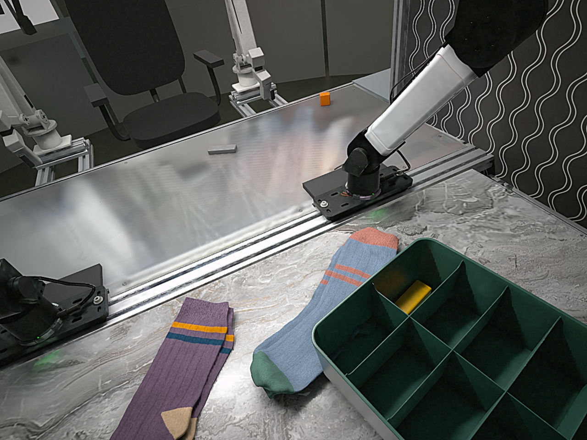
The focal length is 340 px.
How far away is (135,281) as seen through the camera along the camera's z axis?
2.006 feet

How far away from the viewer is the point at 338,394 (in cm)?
43.3

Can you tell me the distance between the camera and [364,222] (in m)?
0.65

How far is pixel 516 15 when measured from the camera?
0.33 metres

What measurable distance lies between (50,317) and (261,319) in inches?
12.86

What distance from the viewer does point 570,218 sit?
650mm

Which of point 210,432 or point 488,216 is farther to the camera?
point 488,216

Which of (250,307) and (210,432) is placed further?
(250,307)

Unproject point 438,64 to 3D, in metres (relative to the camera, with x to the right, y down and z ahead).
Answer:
(0.178, -0.191, 0.421)

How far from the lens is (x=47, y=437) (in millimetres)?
440

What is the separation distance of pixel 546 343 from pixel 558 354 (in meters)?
0.02

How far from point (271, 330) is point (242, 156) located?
49.9cm

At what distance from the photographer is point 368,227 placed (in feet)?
2.04

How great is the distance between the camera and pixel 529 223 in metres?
0.60

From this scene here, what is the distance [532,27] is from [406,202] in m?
0.36

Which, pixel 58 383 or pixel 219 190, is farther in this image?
pixel 219 190

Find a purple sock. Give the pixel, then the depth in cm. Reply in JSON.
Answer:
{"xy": [152, 412], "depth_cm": 44.0}

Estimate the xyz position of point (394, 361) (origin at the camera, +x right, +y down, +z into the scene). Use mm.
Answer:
(132, 186, 448)
